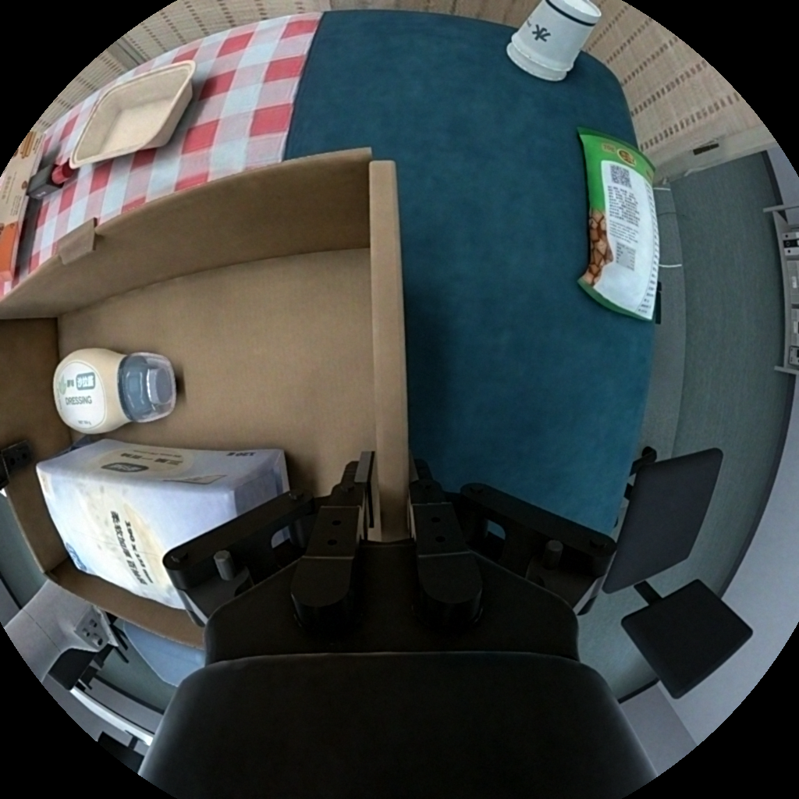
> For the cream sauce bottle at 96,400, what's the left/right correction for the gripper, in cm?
Left by 22.5 centimetres.
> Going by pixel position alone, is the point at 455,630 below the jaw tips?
Yes.
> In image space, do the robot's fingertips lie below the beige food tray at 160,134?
Yes.
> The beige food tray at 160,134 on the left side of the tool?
Yes.
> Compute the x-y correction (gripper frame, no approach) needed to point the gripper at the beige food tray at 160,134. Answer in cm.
Left by 23.2 centimetres and up by 29.3 centimetres.
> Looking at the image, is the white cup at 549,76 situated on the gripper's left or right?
Right.
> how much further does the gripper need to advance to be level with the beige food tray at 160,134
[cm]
9.0 centimetres.
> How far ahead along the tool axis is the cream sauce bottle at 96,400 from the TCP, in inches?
1.1 inches.
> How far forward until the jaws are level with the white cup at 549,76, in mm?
111 millimetres.
